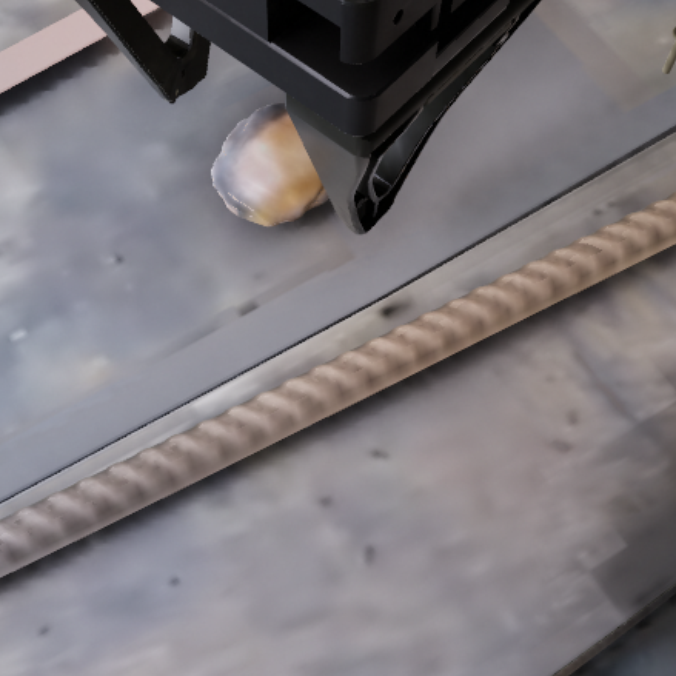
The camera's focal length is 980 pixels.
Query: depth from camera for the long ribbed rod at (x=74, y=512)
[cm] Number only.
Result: 22.3
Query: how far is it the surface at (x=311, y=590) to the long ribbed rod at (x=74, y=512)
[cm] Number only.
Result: 5.8
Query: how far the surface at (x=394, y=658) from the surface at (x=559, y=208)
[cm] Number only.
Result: 13.4
